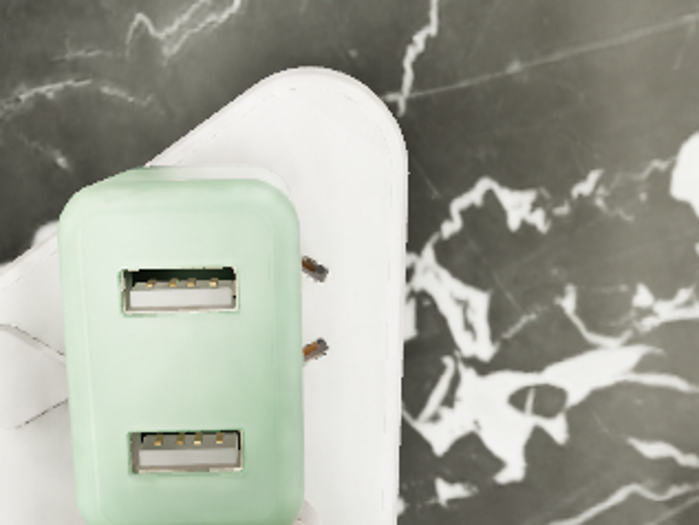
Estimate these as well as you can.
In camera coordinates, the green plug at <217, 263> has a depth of twelve centimetres.
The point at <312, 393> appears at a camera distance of seventeen centimetres.
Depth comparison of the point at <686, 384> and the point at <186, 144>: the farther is the point at <686, 384>.
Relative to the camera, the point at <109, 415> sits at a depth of twelve centimetres.
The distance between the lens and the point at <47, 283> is seventeen centimetres.
